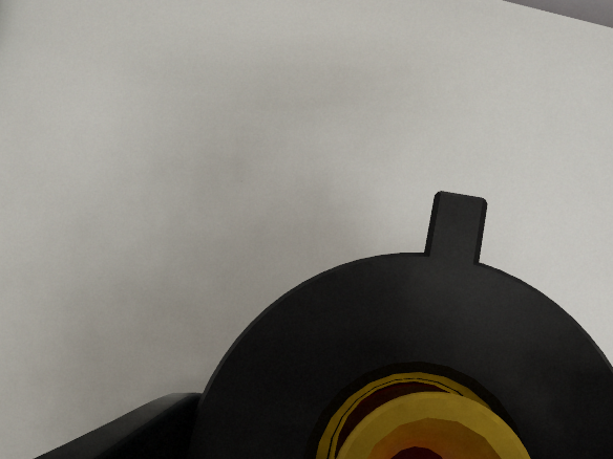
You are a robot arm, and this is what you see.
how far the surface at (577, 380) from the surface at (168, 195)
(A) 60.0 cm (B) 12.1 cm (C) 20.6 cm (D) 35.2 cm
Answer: C
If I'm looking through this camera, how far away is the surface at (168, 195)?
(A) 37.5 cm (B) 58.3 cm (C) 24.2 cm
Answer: C
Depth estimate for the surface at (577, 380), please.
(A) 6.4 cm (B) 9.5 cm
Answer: A
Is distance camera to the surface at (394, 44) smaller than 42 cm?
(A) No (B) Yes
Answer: B
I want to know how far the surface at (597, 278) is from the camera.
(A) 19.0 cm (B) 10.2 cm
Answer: A
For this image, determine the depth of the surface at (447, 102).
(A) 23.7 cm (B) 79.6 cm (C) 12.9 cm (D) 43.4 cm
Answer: A
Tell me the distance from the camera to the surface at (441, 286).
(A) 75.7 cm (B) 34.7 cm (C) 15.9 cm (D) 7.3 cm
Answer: D
